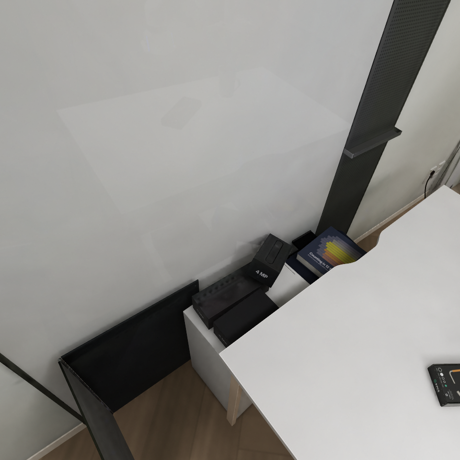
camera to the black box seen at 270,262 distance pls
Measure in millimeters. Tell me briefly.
The camera is 1118 mm from the black box seen at 270,262.

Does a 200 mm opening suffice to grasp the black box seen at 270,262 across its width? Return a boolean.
true

